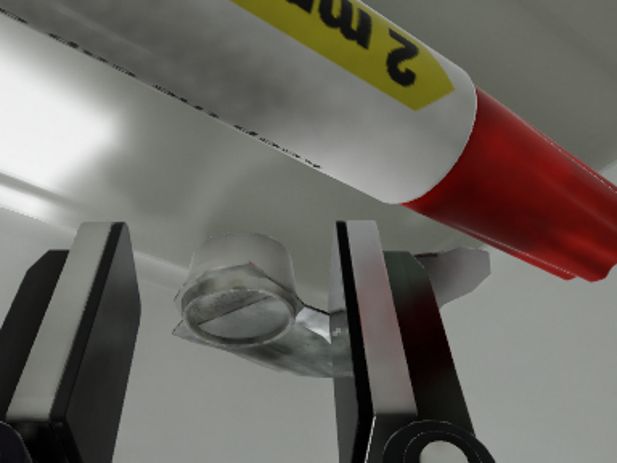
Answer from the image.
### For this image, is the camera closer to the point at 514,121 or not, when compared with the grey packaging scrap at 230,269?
Yes

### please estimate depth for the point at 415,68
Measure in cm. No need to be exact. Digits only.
6

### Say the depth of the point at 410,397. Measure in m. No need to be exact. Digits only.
0.07

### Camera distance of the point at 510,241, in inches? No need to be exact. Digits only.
3

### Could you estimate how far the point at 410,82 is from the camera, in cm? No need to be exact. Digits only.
6

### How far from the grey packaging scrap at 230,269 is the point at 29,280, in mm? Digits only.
29

